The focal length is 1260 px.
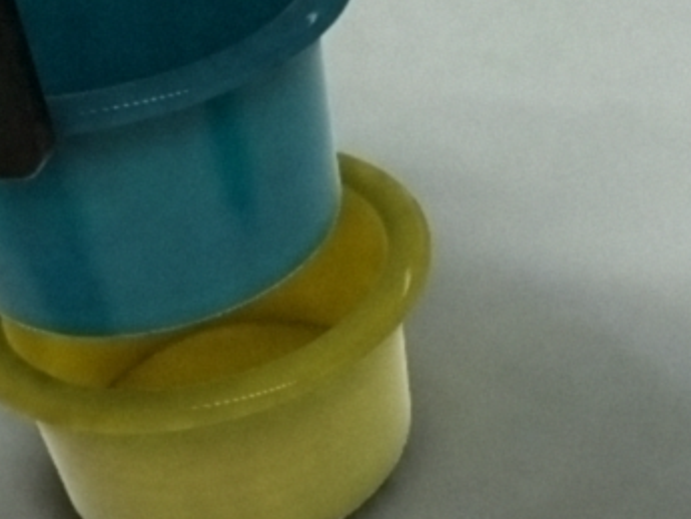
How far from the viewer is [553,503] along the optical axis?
233 mm

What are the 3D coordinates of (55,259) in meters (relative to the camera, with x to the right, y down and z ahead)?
(-0.043, 0.000, 0.193)

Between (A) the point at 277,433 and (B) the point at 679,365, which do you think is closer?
(A) the point at 277,433

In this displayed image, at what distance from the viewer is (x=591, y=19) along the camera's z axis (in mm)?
399

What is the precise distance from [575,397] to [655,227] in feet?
0.211

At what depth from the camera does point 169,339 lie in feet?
0.928

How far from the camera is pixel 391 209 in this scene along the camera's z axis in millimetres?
238

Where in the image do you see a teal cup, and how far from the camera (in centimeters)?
(119, 55), 24.4 centimeters

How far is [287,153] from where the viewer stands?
198mm

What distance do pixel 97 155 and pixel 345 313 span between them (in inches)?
4.05

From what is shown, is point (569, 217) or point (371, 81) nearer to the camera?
point (569, 217)

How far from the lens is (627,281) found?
11.21 inches

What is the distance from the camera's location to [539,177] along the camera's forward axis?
326mm

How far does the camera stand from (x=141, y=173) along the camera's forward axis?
0.184 metres

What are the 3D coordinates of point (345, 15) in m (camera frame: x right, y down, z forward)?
(0.000, -0.082, 0.426)

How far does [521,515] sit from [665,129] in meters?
0.145

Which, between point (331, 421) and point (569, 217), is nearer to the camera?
point (331, 421)

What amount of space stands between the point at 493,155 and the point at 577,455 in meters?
0.117
